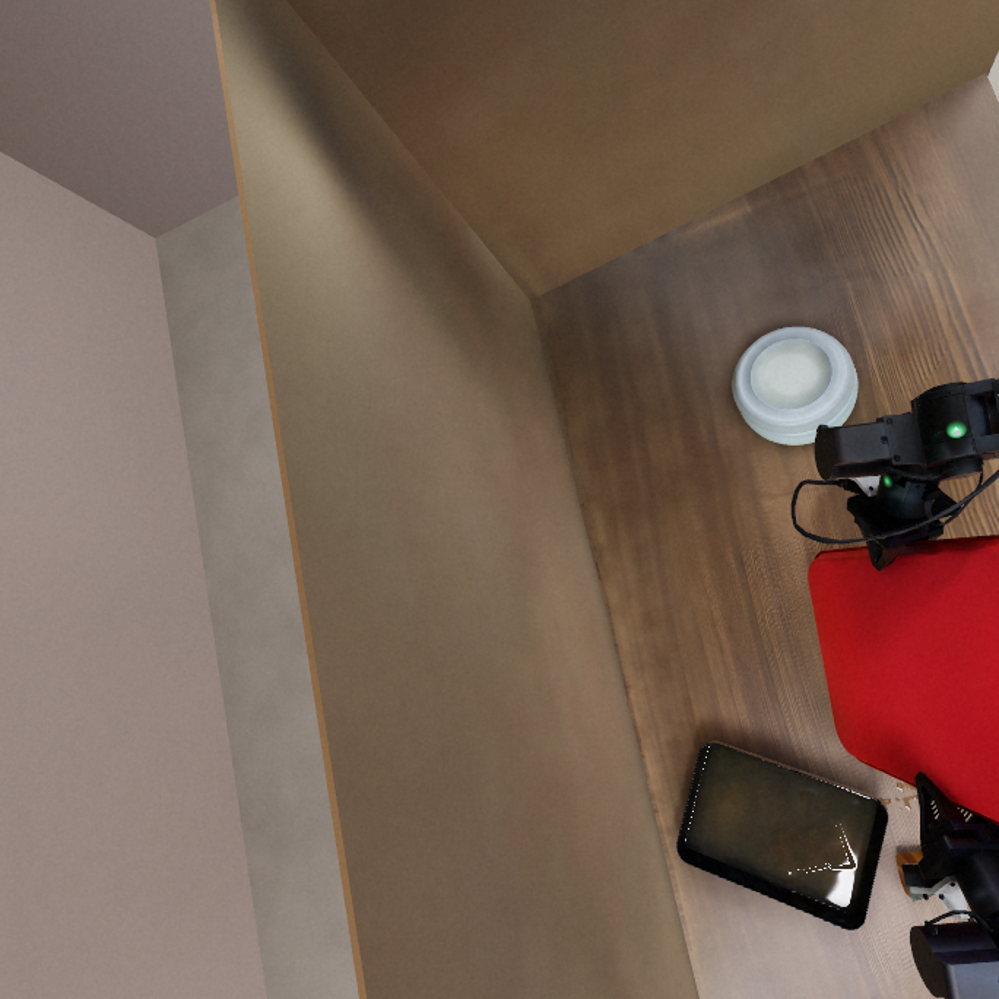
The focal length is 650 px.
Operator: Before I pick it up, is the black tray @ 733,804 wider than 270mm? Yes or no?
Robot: No.
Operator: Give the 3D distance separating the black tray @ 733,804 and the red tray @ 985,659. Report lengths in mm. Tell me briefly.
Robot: I'd say 494mm.
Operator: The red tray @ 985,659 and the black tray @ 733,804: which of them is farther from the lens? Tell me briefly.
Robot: I think the black tray.
